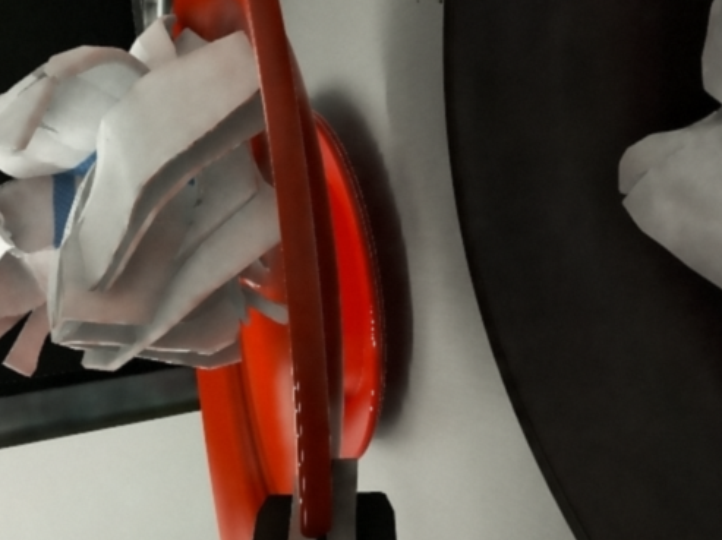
Along the approach axis only, how far from the fingertips to the striped cloth seen at (166, 231)? 0.069 m
For a straight-on approach to the striped cloth seen at (166, 231), what lateral and vertical repositioning does the gripper need first? left: 0.048 m; up: 0.032 m
